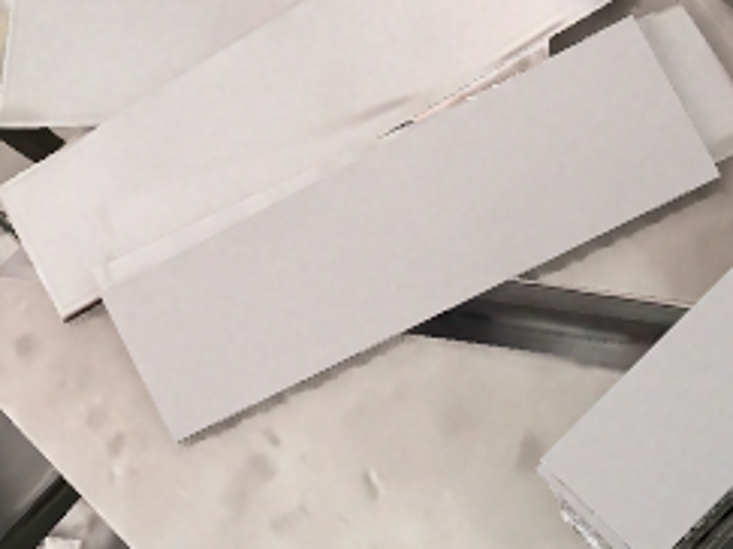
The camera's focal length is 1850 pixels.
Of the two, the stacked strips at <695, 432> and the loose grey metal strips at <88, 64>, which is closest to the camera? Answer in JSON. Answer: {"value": "stacked strips"}
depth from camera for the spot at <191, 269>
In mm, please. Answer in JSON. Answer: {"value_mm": 552}
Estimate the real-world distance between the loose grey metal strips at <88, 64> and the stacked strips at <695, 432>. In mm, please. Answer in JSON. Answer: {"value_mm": 247}
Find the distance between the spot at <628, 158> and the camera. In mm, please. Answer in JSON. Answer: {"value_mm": 539}
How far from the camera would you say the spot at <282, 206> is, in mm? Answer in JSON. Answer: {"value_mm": 552}
